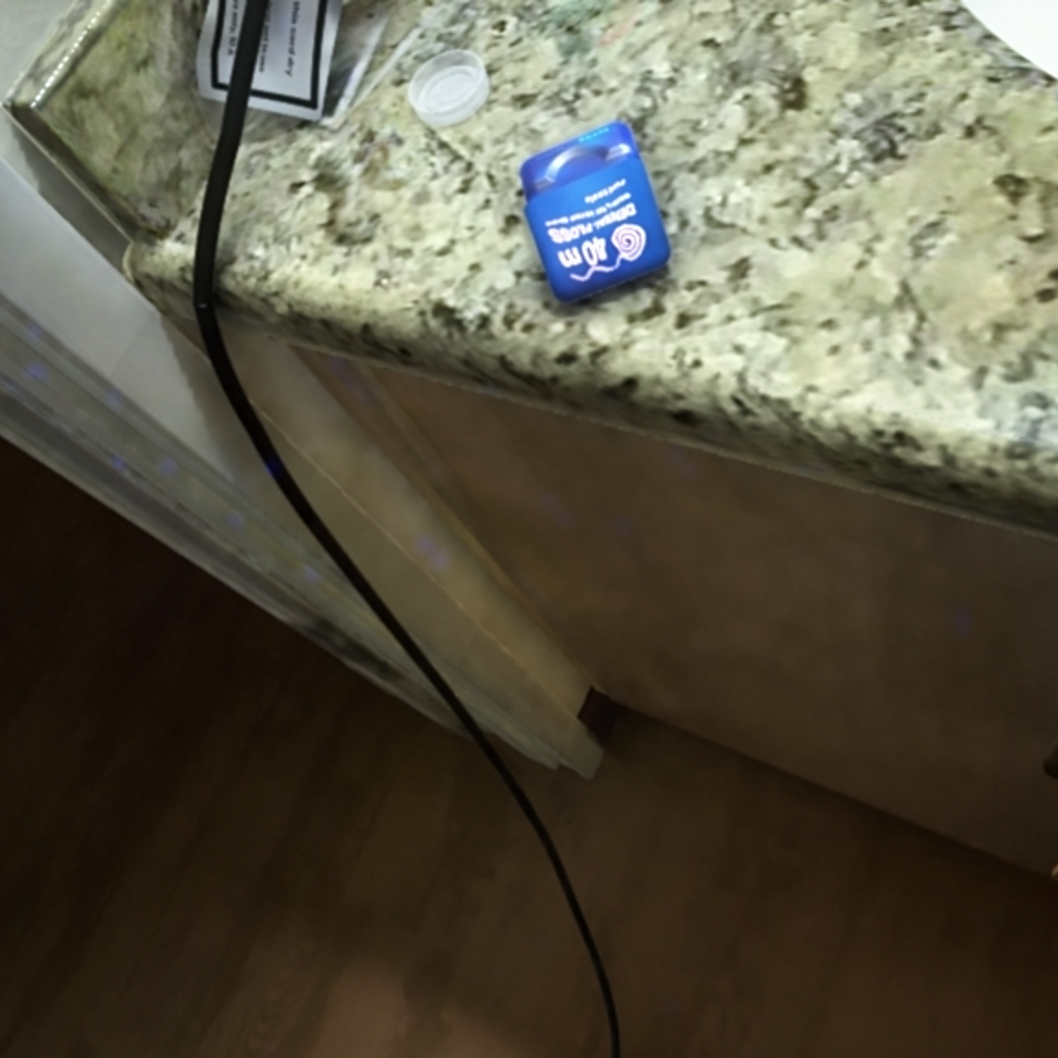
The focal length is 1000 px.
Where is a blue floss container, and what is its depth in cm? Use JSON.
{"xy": [588, 228], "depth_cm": 31.3}
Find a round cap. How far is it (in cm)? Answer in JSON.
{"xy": [465, 87], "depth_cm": 39.2}
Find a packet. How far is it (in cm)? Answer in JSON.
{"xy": [270, 63], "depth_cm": 40.3}
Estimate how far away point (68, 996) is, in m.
1.217
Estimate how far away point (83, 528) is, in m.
1.549
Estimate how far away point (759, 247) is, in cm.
31.3
